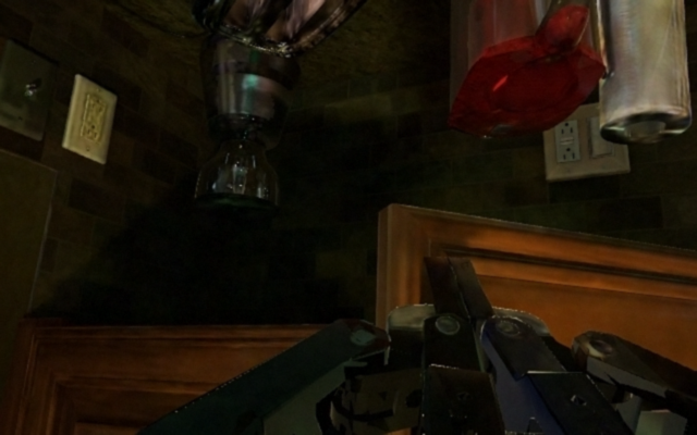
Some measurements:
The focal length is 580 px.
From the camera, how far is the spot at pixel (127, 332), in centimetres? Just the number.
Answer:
63.9
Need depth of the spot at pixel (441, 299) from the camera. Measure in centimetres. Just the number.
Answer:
14.1
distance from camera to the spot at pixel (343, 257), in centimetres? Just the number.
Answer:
100.7
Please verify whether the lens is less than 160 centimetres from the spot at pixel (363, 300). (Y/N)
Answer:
Y
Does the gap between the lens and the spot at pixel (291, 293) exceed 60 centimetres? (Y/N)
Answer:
Y
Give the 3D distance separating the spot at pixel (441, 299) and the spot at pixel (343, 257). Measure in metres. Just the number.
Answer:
0.868
